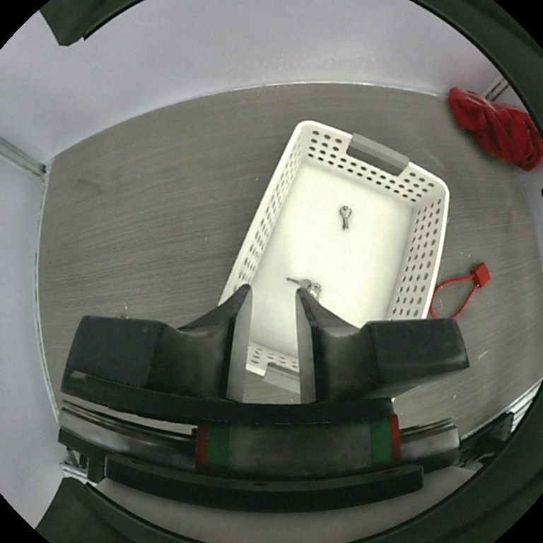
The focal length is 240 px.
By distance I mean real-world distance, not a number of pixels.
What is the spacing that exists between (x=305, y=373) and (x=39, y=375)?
24.90 inches

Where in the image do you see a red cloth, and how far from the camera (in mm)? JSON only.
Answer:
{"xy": [495, 131], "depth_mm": 265}

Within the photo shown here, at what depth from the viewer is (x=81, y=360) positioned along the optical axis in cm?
3.3

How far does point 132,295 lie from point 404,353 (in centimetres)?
36.4

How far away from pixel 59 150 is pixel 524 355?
1.159m

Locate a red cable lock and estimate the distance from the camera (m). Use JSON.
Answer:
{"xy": [483, 274], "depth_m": 0.289}

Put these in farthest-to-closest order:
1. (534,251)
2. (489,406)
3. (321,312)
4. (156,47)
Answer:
(534,251) > (489,406) > (156,47) > (321,312)

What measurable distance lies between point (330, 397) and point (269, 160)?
0.341 metres

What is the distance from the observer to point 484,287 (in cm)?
30.7

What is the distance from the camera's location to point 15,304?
0.315 metres

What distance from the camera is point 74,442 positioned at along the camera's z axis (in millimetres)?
27

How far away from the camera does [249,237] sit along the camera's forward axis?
0.237 metres

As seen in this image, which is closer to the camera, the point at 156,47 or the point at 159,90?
the point at 156,47

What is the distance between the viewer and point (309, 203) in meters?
0.325

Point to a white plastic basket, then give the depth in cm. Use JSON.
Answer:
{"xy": [302, 219], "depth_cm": 32.2}

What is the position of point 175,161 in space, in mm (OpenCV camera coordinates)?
(-154, -177, 341)

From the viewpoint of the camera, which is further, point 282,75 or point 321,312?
point 282,75

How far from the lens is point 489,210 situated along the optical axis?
12.73 inches

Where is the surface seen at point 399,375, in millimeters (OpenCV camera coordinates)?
(20, 17, 32)

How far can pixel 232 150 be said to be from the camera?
0.341m
